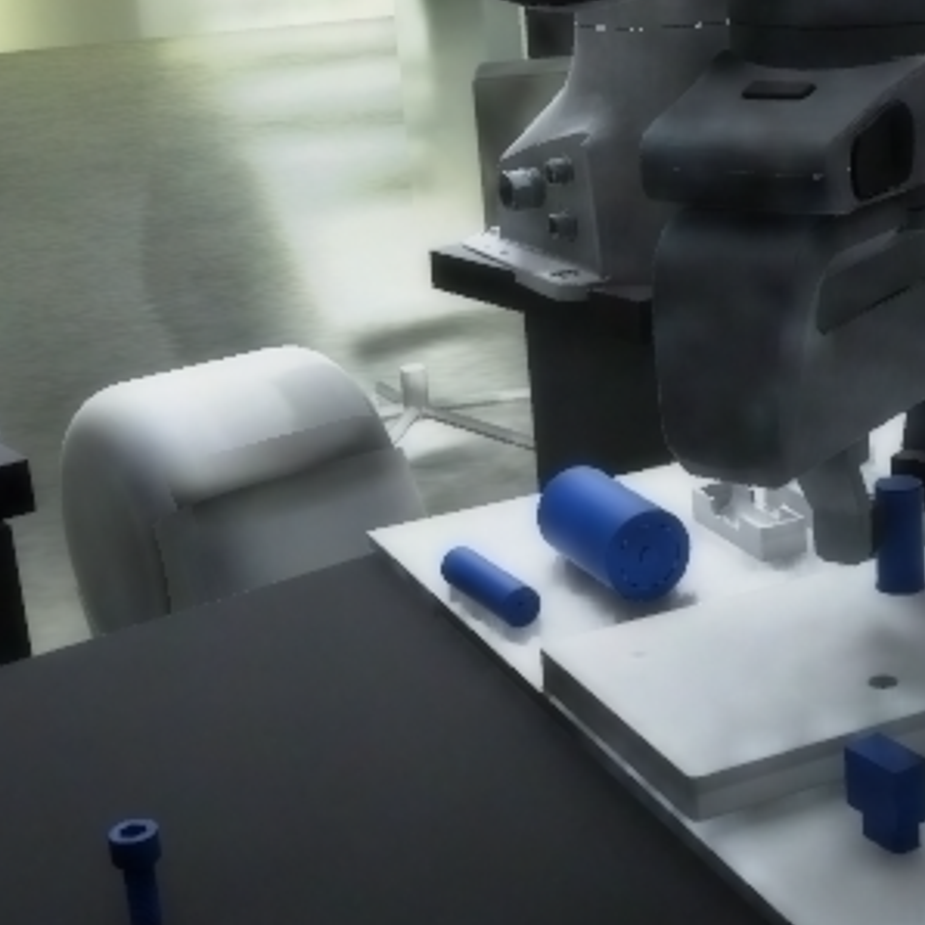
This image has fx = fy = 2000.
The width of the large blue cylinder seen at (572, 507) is 3.2 centimeters.
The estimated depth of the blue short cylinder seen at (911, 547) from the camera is 64.3 centimeters.
